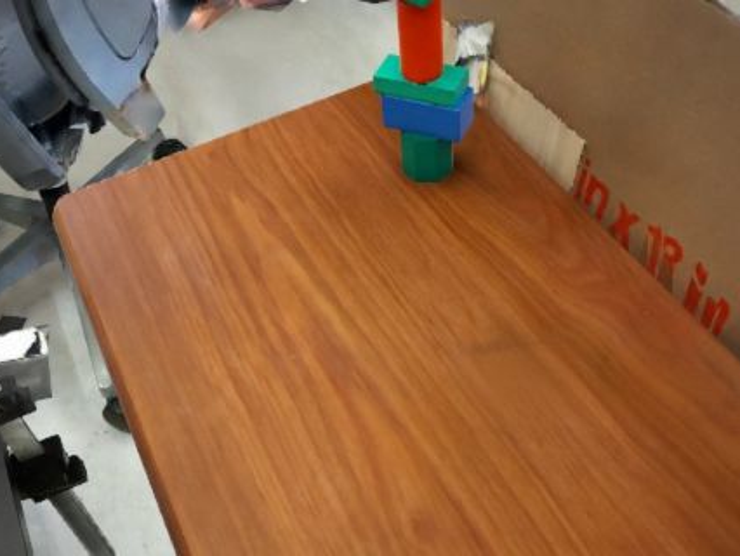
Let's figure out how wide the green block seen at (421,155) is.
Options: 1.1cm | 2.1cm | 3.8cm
3.8cm

